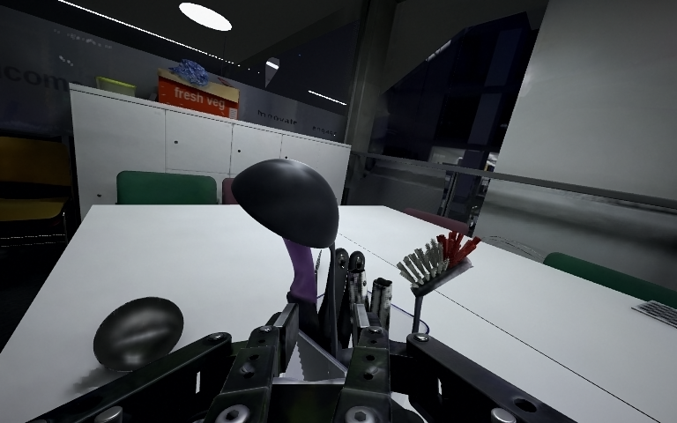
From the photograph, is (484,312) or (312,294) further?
(484,312)

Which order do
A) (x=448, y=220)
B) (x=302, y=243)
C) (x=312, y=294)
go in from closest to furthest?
1. (x=302, y=243)
2. (x=312, y=294)
3. (x=448, y=220)

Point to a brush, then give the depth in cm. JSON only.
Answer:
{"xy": [448, 270], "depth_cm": 22.0}

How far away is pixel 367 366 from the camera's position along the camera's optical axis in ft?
0.224

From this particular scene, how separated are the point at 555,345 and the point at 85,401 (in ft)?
2.386

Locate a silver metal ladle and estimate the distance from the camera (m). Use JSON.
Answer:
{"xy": [147, 344], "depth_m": 0.328}

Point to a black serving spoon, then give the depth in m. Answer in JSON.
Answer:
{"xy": [277, 195], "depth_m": 0.144}

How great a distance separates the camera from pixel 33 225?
47.21 inches

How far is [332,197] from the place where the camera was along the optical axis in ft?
0.570

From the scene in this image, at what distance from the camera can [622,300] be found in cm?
79.0

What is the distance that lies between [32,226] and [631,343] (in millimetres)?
2364

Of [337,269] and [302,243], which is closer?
[302,243]

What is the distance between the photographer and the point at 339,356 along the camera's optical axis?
21.5cm

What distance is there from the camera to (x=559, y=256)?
113.9 cm

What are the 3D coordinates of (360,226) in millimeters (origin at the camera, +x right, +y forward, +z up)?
(103, 1112, -69)

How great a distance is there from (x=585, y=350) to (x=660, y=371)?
132 millimetres

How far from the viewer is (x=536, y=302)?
2.199 feet

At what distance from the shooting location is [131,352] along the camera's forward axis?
314mm

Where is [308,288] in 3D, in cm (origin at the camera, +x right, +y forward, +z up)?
(-2.9, 22.6, -7.5)

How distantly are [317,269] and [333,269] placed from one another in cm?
45.8
